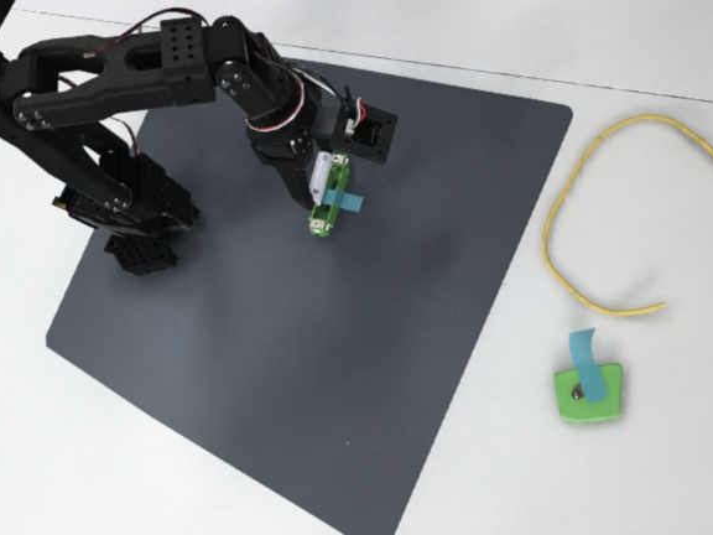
I'd like the distance from the camera to the point at <62, 119>. Answer: 15.0 inches
So which is further, the green block at <588, 393> or the green battery holder at <321, 227>? Answer: the green battery holder
How far is the blue tape strip at <350, 204> from where the picture was taken? Answer: 22.0 inches
what is distance of the white battery at <322, 171> to the camera Answer: 20.8 inches
